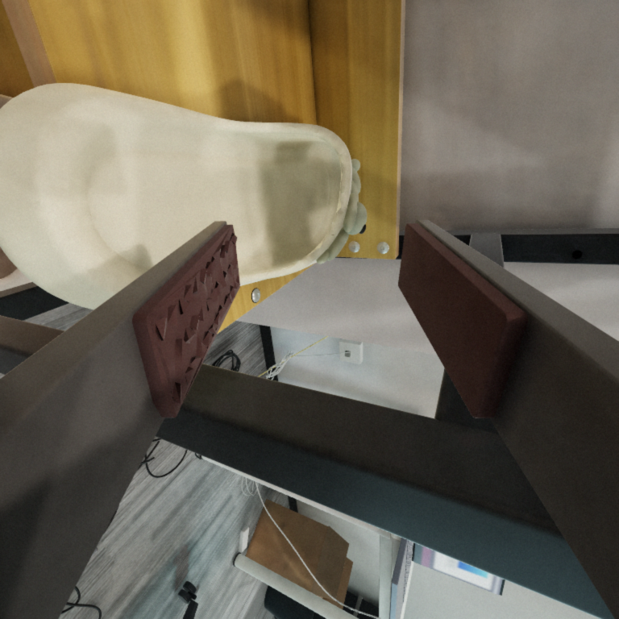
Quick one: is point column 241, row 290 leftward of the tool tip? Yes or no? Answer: yes
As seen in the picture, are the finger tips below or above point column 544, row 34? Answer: below
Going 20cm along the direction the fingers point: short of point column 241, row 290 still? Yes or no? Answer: no
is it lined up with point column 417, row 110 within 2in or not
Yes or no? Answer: no
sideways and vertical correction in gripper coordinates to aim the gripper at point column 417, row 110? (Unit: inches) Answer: 3.8in to the right; 2.1in up
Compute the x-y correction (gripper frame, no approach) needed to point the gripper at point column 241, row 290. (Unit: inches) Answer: 2.1in to the left; 2.6in down
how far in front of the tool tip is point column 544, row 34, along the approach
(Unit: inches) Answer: 9.4in
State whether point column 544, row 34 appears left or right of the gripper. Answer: right
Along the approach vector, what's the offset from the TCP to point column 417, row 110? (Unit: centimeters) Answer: 27.6cm
